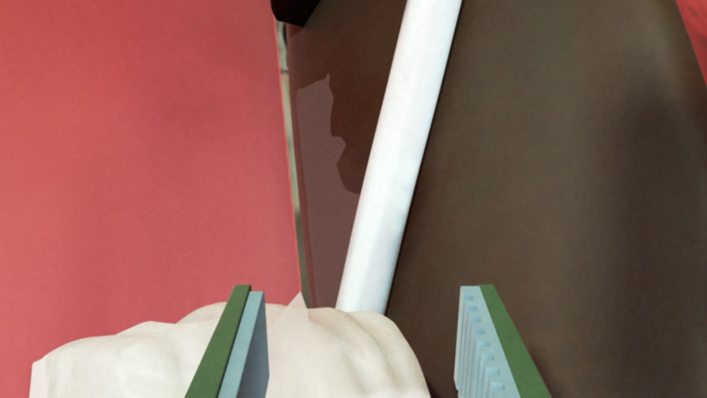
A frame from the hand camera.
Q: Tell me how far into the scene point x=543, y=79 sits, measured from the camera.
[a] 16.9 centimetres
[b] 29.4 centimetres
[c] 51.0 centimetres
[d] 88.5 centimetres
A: [c]
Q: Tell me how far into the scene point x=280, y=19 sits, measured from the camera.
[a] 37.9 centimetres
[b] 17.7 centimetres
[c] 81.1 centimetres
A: [c]
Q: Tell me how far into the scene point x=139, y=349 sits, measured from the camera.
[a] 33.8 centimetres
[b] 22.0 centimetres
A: [a]
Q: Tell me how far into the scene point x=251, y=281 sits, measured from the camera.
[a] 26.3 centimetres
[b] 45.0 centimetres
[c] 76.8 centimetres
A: [c]
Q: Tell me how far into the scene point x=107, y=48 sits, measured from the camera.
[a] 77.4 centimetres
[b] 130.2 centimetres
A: [a]
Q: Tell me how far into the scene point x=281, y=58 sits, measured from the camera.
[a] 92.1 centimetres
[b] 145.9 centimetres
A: [a]
